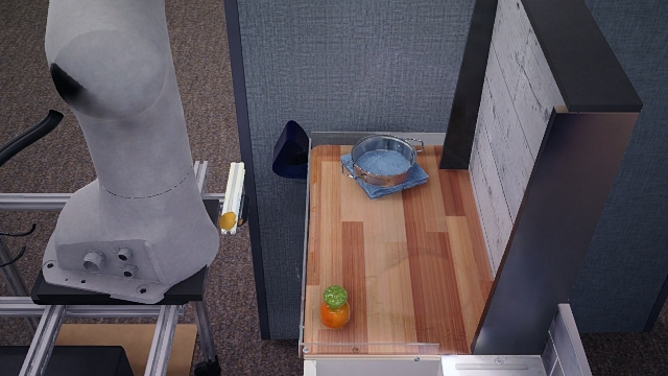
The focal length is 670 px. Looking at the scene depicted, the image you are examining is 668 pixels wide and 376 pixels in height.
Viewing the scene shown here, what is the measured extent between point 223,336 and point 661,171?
36.24 inches

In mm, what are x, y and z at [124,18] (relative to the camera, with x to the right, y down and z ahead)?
(-179, -145, 573)

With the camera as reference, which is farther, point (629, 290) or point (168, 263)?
point (629, 290)

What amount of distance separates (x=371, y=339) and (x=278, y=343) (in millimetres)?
659

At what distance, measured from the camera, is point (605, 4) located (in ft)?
3.191

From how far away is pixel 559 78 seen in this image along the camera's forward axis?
575mm

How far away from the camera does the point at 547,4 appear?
26.49 inches

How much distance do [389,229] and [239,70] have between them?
33.6cm

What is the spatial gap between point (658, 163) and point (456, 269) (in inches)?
19.90

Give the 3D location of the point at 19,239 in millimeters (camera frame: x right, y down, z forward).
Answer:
(-775, 127, 1649)

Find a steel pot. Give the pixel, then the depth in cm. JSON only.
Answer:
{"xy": [403, 145], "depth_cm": 103.0}

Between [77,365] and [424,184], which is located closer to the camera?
[77,365]

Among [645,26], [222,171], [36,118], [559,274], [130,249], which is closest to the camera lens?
[559,274]

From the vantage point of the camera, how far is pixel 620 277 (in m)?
1.337

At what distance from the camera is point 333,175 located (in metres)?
1.025

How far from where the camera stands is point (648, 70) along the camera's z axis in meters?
1.043

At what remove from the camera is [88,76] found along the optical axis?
1.843 feet

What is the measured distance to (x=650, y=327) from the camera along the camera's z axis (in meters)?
1.433
